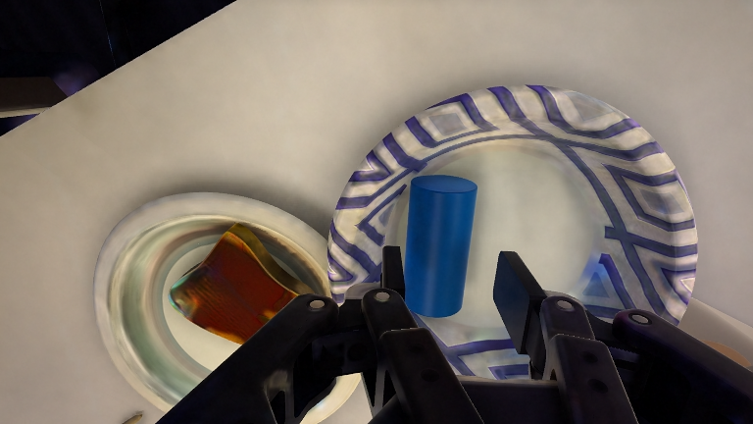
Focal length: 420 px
Tell me the sideways offset of point 175,248 relative to the end effector. Give it in cm. Roughly is fine. Return JSON. Use signs: + is left.
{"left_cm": 14}
Is the blue cylinder less than 5 cm from where the fingers end? Return JSON.
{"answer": true}
Depth reading at point 329,400, in cm? Roughly is fine. Return JSON.
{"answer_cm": 23}
I'm the arm. In my wrist camera, how far is point 470,157 above or below where I'm pointing, in cm? Roughly is fine. Return JSON. Count down as positive.
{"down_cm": -4}
Point 470,157, left of the hand or right of it? Return JSON.
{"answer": "right"}
In the end effector frame, what up/down move lines me up with point 329,400, in cm? Roughly is fine. Return JSON. Count down as positive.
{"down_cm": 10}
Project the fingertip-to-point 470,157 vector onto the approach axis: how long is it, in cm? Roughly is fine. Return JSON.
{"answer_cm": 4}
